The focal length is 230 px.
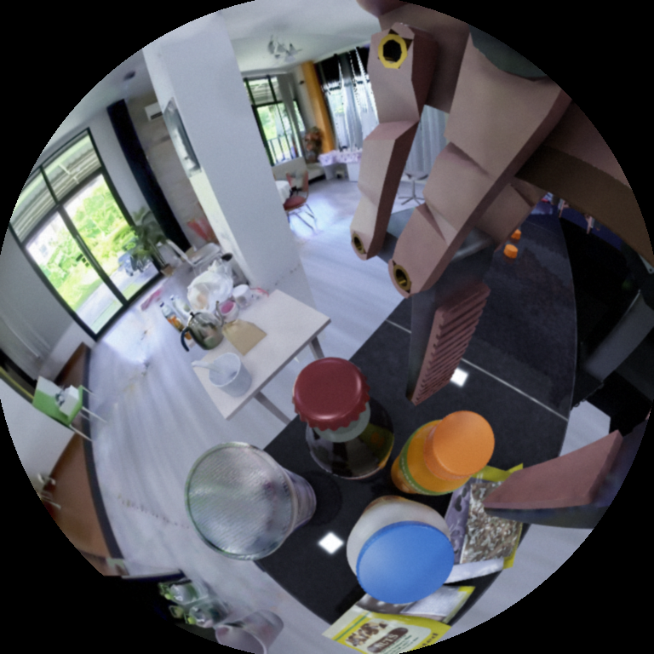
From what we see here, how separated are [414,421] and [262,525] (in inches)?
7.60

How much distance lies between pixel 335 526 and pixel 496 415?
0.222 metres

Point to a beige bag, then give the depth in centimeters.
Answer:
(243, 334), 91.4 centimeters

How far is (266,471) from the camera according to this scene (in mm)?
133

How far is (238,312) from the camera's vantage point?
108.9cm

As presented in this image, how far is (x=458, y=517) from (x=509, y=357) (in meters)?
0.225

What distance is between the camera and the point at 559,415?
0.174 meters

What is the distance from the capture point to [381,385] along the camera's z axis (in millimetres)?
275

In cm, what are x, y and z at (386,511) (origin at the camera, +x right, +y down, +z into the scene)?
(2.9, 9.1, 8.5)

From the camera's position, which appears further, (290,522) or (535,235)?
(535,235)

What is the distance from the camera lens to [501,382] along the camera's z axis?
233mm

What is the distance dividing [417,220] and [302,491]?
0.678ft

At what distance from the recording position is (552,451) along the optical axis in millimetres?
153

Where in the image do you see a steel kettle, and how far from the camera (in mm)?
(203, 327), 899 mm

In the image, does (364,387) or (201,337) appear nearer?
(364,387)

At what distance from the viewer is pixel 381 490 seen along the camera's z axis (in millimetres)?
194

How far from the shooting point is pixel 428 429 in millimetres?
109

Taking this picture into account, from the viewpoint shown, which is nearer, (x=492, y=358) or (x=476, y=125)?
(x=476, y=125)

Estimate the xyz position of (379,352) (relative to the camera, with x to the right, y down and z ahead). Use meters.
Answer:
(0.071, 0.034, 0.306)
